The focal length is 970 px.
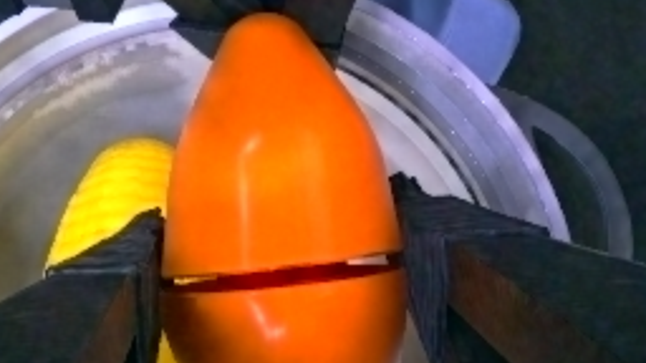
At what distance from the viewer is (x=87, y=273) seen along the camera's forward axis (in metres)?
0.121

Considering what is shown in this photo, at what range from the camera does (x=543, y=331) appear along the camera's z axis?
9.7 centimetres

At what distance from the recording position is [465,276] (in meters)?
0.121

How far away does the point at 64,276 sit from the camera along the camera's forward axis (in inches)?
4.74

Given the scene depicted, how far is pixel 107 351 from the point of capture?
10.5 centimetres

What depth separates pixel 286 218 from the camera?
127mm

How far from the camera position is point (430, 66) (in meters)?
0.171
